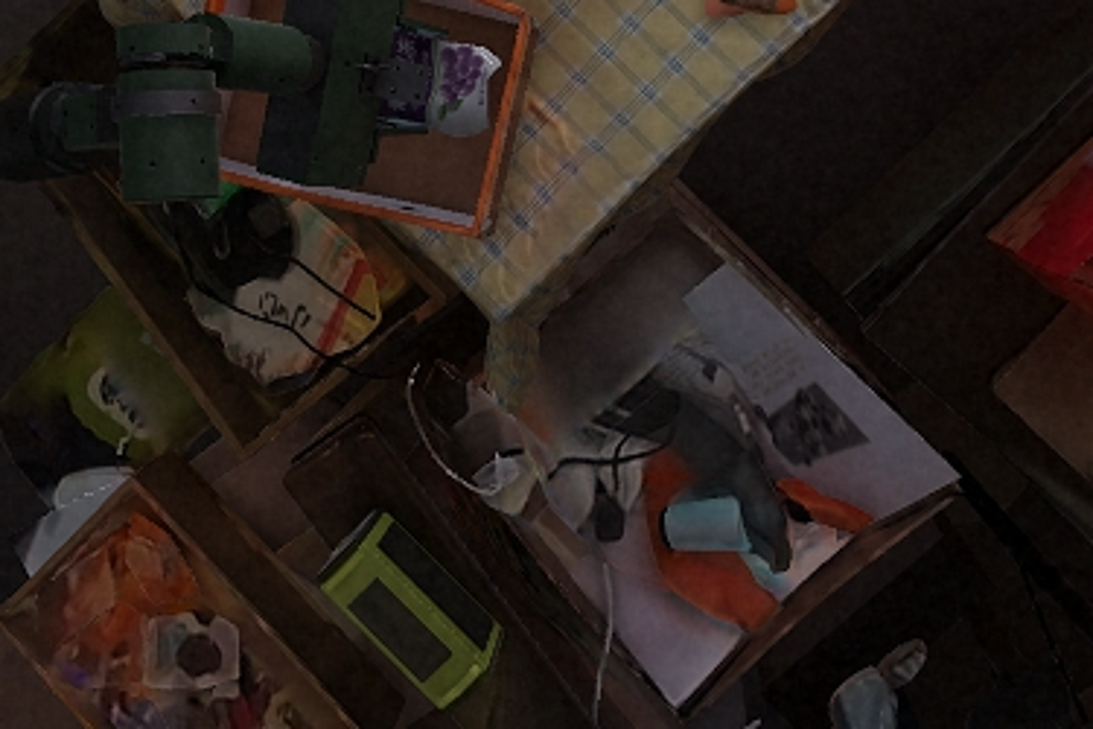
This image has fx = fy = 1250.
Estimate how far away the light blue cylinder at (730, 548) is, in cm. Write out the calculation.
Actual span: about 12.0 cm
Endpoints: (701, 501), (772, 615)
Apparent span = sqrt((772 - 701)^2 + (615 - 501)^2) = 134 px
Depth = focal length * actual span / apparent span = 1250 * 12.0 / 134 = 111.9 cm
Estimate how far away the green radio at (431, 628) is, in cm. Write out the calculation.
Actual span: about 16.0 cm
Endpoints: (342, 539), (484, 681)
Apparent span = sqrt((484 - 342)^2 + (681 - 539)^2) = 201 px
Depth = focal length * actual span / apparent span = 1250 * 16.0 / 201 = 99.5 cm
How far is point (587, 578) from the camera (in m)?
1.243
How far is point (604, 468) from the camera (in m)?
1.203
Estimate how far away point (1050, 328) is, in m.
1.099
